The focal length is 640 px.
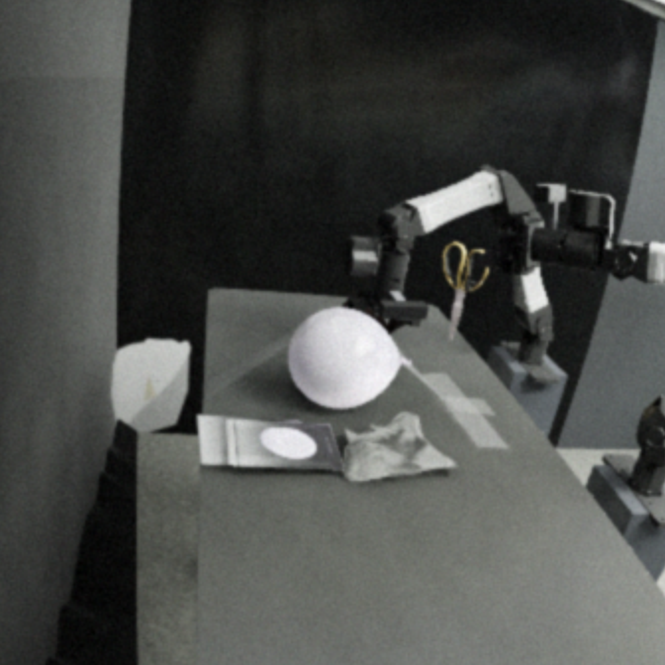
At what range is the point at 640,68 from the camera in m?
2.153

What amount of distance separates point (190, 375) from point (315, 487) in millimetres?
1585

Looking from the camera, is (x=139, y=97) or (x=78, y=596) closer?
(x=78, y=596)

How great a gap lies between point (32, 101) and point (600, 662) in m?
1.168

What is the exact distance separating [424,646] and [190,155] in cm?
180.2

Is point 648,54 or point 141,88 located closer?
point 141,88

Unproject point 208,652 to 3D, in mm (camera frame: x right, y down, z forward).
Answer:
(-117, 312, 559)

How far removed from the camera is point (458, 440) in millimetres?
1031

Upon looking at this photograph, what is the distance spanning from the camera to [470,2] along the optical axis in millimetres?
1984

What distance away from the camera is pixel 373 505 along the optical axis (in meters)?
0.832

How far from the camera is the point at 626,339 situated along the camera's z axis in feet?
8.553

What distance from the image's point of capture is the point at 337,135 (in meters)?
2.101

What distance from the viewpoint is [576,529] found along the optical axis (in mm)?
837

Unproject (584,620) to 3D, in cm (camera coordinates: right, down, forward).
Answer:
(30.9, 33.4, 66.5)

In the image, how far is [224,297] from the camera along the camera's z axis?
59.75 inches

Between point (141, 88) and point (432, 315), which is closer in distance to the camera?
point (432, 315)

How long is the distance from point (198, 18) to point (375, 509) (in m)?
1.711
